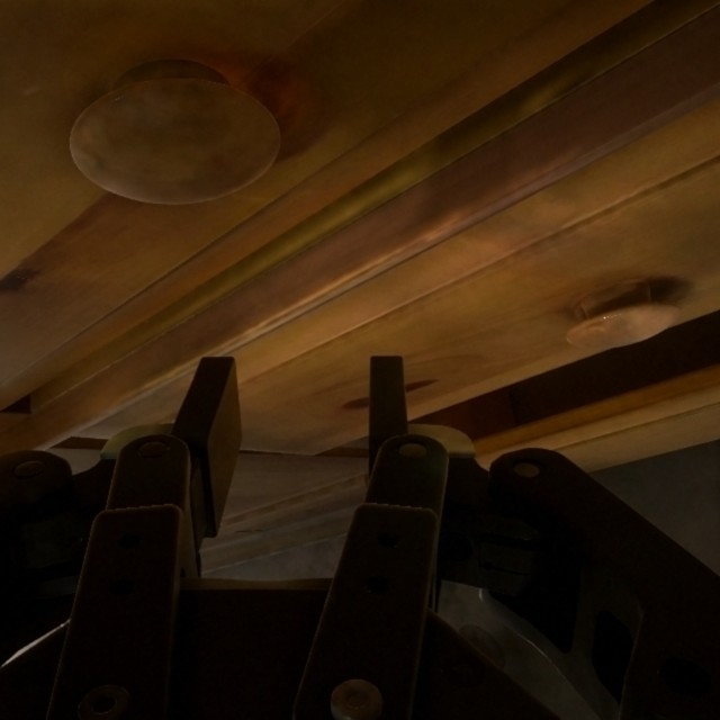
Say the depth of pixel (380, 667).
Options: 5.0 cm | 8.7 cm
8.7 cm
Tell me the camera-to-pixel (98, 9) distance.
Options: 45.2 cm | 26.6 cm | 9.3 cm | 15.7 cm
15.7 cm
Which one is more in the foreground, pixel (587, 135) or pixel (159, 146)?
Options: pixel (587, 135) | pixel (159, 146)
pixel (159, 146)
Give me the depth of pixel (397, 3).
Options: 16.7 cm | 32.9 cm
16.7 cm
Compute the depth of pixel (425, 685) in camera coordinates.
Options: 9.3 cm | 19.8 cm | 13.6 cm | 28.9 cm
9.3 cm
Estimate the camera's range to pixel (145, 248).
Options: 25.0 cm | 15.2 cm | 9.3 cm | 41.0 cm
25.0 cm
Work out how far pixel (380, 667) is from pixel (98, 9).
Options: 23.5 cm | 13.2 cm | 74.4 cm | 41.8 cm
13.2 cm
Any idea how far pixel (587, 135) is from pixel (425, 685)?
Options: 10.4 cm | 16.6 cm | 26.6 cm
16.6 cm
